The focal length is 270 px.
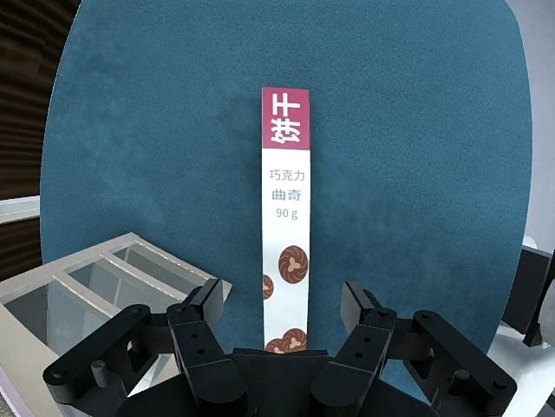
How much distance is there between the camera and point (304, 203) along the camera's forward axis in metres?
0.230

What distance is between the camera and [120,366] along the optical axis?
0.072m

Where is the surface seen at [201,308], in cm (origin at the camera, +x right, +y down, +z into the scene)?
(-3.3, 4.4, 10.9)

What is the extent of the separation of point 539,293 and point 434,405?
459 millimetres

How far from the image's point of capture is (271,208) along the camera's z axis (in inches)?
9.00

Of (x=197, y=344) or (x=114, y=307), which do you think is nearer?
(x=197, y=344)

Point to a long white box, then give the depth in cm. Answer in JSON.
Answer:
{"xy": [280, 149], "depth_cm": 22.4}

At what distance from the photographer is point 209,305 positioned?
11.9 centimetres

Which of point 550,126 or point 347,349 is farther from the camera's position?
point 550,126

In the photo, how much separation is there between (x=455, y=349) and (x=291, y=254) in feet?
0.569

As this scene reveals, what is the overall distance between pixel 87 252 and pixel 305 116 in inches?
8.97

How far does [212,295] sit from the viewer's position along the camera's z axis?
0.124m

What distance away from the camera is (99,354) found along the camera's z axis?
2.46 inches

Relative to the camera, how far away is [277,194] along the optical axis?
0.227 m

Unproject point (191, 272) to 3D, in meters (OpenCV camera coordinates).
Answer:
(-0.095, 0.071, 0.282)

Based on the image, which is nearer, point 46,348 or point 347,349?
point 347,349

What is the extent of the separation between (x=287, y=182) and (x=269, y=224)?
0.039 m

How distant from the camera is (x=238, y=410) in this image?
48 mm
